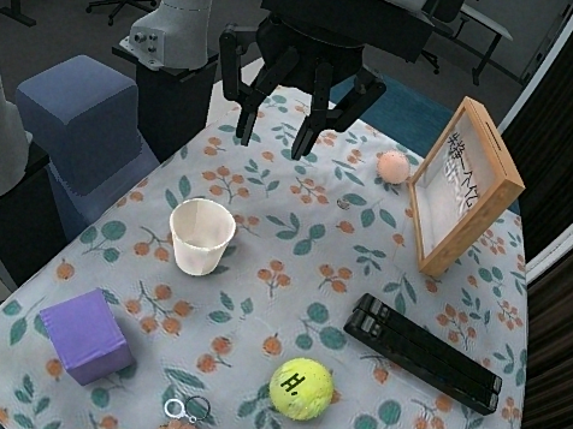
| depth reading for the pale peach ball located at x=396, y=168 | 652 mm |
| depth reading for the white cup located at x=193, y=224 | 455 mm |
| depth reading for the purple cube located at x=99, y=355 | 289 mm |
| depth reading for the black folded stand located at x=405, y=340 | 447 mm |
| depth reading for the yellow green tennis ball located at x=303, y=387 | 336 mm |
